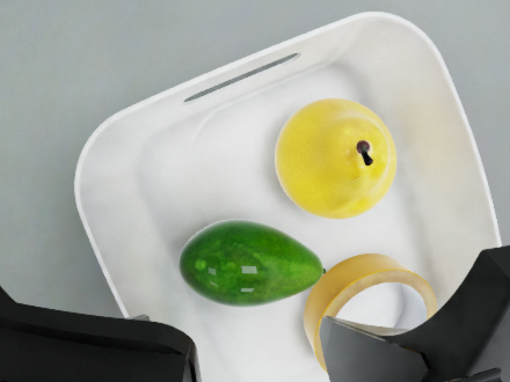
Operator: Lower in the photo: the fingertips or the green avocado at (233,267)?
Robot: the fingertips
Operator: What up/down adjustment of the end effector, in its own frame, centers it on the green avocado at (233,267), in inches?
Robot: down: 0.5
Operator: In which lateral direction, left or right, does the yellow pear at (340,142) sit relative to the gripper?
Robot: right
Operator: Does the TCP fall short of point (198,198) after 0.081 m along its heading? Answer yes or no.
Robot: yes
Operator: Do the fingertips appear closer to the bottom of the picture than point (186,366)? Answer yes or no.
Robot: no
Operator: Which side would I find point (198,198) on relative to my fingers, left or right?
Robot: left
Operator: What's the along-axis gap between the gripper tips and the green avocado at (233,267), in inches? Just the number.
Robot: 2.1
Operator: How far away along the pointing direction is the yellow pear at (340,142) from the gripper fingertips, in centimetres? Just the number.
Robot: 5.4
